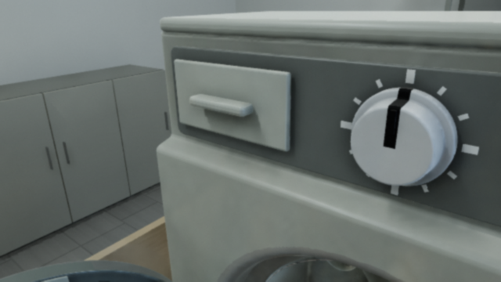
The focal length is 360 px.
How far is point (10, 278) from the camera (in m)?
0.216
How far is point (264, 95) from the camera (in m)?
0.223
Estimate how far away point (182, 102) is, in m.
0.274
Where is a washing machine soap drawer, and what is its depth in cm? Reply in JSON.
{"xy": [234, 90], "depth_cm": 23.7}
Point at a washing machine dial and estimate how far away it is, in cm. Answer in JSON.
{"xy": [405, 131], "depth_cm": 16.1}
